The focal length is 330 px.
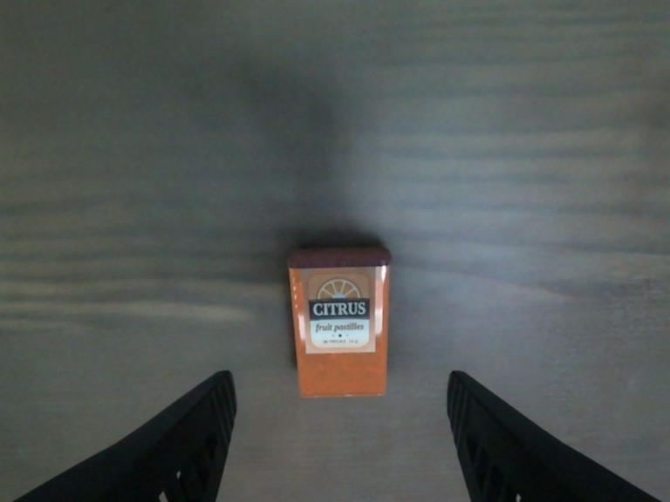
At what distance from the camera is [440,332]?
0.480ft

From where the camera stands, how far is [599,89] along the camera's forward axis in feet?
0.377

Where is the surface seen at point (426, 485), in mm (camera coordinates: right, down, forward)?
(49, 126, 176)

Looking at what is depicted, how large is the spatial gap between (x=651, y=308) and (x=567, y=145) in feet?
0.277

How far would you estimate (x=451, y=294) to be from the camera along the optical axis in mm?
140

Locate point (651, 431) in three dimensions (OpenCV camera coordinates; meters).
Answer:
(0.159, 0.091, 0.164)

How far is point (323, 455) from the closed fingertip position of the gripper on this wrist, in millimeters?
101

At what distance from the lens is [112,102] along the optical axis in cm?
11.7

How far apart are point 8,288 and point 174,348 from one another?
73 mm

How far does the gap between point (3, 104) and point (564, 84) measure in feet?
0.655

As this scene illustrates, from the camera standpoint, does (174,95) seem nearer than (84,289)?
Yes

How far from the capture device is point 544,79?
11.4 centimetres

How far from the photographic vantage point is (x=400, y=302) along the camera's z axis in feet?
0.465

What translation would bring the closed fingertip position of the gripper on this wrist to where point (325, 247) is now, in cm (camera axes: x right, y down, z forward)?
(-0.5, -4.2, 4.0)

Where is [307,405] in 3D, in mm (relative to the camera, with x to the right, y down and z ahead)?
(-13, 76, 160)

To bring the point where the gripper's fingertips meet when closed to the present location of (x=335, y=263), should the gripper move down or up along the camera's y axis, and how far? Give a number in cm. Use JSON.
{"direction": "up", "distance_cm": 3.5}

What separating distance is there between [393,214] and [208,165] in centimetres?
7.4

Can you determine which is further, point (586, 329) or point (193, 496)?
point (586, 329)

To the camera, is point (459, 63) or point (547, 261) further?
point (547, 261)

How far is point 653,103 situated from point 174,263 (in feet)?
0.625

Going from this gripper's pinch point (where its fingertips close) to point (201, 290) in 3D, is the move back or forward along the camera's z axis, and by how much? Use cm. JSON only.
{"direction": "forward", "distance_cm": 4.6}

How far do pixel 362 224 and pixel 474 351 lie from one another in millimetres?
80

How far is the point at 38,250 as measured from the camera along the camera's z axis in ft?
0.443

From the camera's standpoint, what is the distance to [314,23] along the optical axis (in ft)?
0.358

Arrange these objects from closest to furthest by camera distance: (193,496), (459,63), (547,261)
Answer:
(193,496) → (459,63) → (547,261)

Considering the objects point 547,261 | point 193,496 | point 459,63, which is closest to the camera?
point 193,496

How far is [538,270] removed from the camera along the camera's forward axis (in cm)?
13.7
